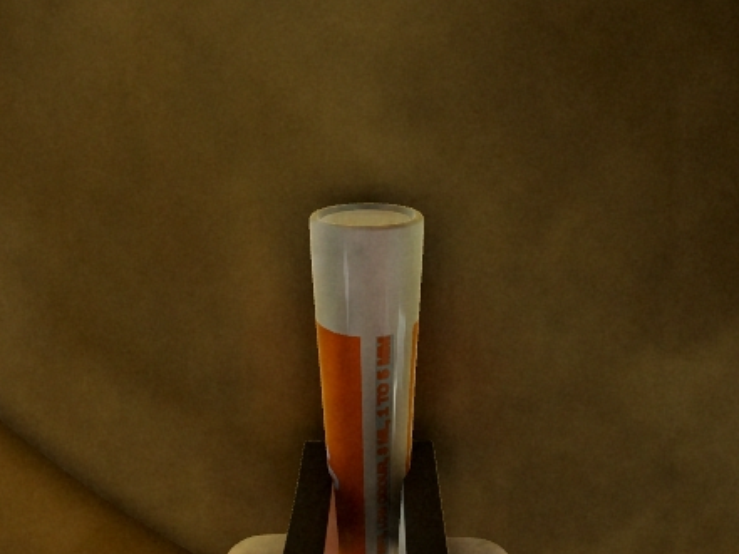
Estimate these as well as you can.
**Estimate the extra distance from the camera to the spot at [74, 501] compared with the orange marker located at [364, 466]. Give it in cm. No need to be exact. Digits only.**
3

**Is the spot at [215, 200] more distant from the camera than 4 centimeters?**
Yes.

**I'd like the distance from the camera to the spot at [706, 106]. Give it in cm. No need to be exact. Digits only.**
8

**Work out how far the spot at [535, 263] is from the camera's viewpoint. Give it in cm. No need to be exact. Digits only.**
9

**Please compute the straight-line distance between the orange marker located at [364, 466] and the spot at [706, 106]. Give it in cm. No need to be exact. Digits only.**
10

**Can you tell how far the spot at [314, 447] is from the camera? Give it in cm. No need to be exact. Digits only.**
10

